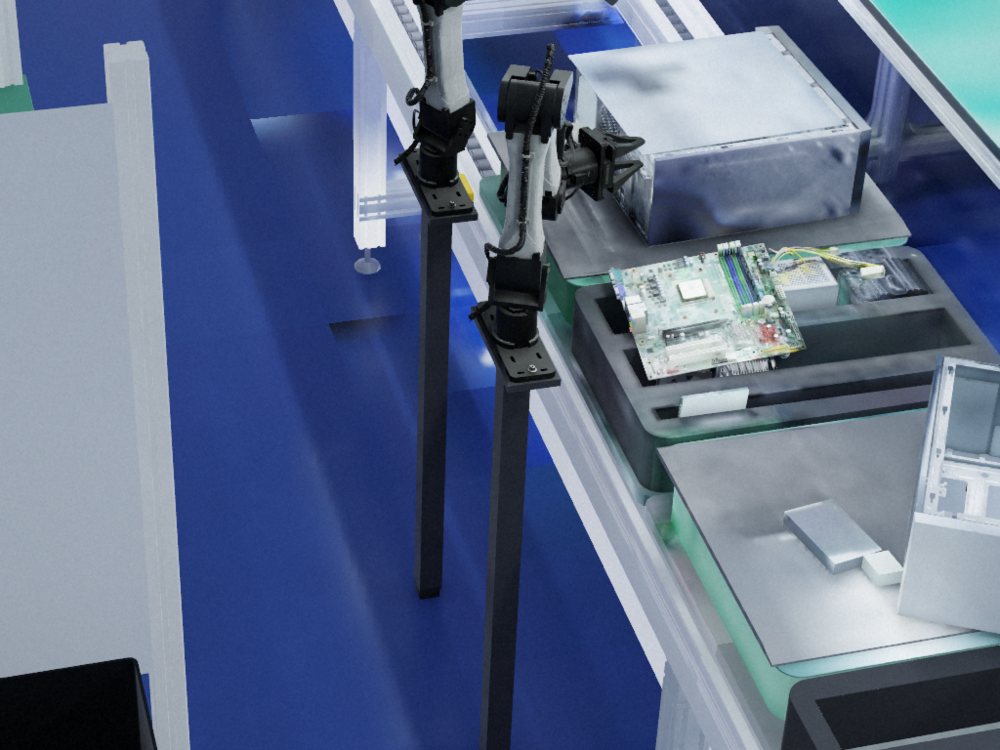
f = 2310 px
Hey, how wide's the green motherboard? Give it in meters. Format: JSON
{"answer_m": 0.24}

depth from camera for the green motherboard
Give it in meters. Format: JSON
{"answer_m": 3.55}

